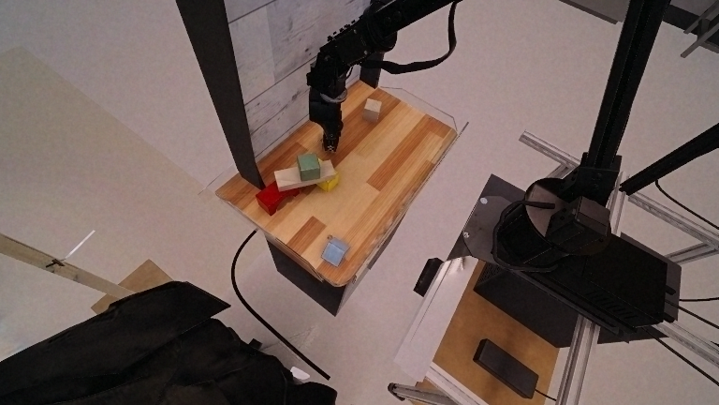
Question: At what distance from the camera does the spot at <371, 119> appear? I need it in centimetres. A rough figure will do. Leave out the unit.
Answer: 58

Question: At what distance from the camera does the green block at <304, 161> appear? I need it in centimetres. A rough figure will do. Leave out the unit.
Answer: 42

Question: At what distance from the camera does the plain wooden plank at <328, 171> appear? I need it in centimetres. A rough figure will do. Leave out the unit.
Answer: 46

